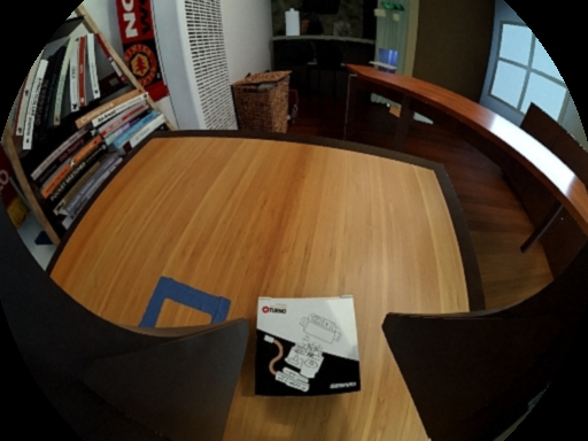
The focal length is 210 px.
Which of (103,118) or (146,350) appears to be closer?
(146,350)

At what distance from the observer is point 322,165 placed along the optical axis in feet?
0.850

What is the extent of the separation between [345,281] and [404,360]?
9.6 cm

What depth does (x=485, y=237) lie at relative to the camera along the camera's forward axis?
863 mm

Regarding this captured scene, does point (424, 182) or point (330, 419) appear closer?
point (330, 419)

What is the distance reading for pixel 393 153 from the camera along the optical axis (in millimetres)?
286

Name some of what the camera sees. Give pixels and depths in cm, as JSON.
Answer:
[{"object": "book", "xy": [71, 148], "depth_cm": 28.0}]

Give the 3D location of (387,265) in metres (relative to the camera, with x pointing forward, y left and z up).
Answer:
(0.174, -0.085, -0.041)

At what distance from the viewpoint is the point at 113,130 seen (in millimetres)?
395

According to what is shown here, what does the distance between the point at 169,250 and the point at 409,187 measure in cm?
28.7

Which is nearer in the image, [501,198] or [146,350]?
[146,350]

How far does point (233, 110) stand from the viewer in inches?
49.56

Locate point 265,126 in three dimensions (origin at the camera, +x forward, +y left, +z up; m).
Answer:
(1.362, 0.197, 0.656)

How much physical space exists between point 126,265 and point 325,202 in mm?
225

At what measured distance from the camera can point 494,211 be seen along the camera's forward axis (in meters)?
0.998

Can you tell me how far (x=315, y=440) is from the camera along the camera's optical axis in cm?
8.7

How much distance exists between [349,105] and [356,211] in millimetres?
1112

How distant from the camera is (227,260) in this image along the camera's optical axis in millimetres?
177
